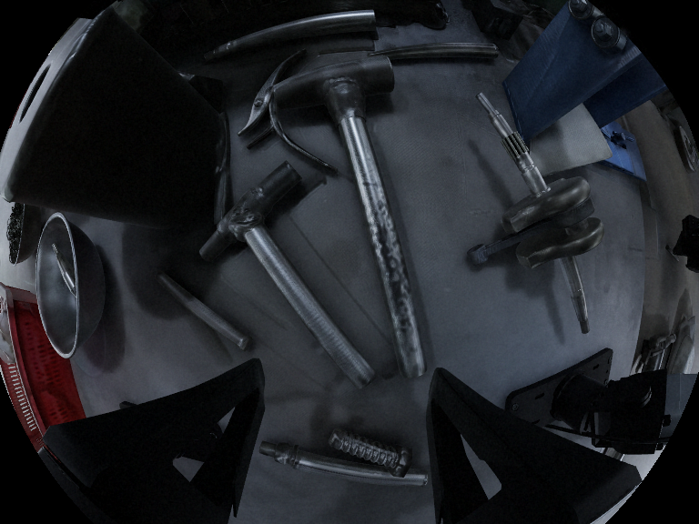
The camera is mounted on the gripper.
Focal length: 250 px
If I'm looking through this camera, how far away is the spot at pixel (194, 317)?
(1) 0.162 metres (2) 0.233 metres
2
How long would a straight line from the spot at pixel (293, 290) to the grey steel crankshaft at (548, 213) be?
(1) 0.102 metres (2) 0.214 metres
2
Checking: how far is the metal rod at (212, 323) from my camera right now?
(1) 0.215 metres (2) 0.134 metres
1
